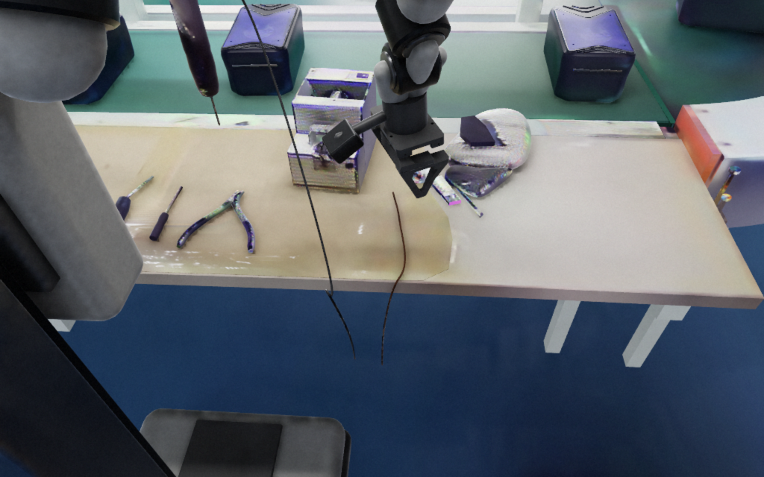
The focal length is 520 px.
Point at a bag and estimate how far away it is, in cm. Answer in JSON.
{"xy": [480, 136], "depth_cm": 89.6}
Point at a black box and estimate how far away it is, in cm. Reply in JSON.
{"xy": [601, 46], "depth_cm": 102.2}
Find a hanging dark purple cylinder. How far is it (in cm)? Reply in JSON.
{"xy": [201, 78], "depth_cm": 72.3}
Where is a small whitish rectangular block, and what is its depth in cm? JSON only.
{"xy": [451, 196], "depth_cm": 86.9}
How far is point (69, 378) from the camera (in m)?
0.510
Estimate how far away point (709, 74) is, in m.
1.137
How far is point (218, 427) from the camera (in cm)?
117.9
